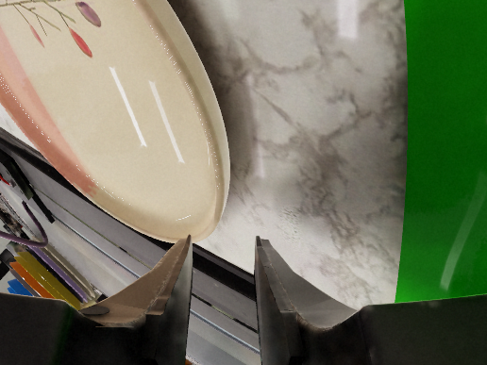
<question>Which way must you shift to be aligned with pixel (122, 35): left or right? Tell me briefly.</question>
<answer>Left, I think.</answer>
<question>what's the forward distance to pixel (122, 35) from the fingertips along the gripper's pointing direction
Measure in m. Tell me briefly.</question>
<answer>Around 0.038 m forward.</answer>
